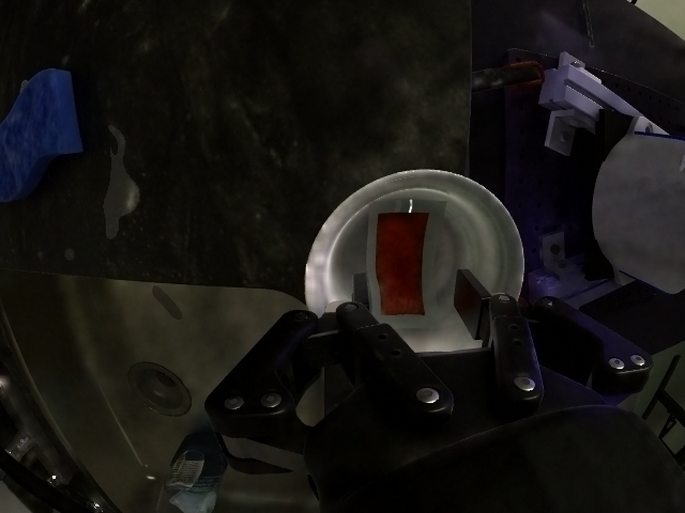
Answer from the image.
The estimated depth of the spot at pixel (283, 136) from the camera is 0.181 m.
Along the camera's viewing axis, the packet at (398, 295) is 0.204 m out.
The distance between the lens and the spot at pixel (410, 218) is 0.186 m.
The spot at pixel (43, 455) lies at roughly 0.276 m from the camera.
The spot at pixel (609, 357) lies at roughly 0.074 m from the camera.
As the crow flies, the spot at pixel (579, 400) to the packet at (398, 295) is 0.142 m.
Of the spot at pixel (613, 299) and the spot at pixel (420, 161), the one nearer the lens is the spot at pixel (420, 161).
